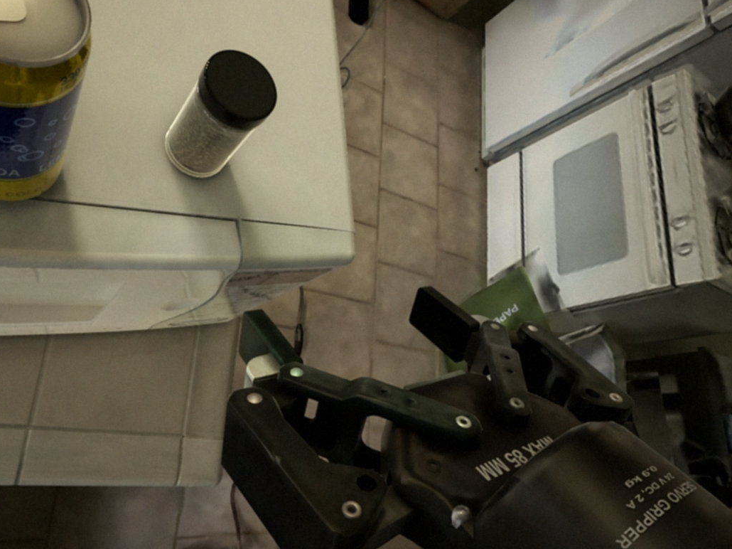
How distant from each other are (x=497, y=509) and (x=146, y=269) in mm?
286

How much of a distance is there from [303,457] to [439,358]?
1993mm

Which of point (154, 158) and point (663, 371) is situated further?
point (663, 371)

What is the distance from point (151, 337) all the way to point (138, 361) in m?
0.031

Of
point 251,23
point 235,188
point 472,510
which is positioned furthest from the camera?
point 251,23

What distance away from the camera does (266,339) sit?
197 millimetres

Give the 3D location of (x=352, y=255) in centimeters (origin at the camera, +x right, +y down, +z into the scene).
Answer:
(-1.1, -1.5, 43.6)

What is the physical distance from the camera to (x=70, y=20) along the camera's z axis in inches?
8.24

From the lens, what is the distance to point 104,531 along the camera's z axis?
1.348 m

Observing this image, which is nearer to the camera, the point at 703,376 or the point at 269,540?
the point at 269,540

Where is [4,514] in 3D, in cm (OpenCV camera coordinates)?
(-84.0, 55.8, 124.9)

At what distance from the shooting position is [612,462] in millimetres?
138

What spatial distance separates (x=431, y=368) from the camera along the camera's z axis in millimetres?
2061

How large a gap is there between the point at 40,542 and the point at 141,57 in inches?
52.87

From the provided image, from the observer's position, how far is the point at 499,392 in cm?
18.9

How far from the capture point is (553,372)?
230mm

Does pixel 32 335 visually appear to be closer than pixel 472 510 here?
No

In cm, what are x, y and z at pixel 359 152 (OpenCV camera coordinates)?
(-2.7, -47.6, 212.3)

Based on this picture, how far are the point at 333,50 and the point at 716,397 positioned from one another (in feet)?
5.873

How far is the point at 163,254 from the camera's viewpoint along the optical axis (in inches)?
13.92

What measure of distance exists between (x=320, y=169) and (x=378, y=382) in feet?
0.949

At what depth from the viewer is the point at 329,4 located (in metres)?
0.486

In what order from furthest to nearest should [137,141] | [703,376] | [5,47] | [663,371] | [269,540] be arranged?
1. [663,371]
2. [703,376]
3. [269,540]
4. [137,141]
5. [5,47]
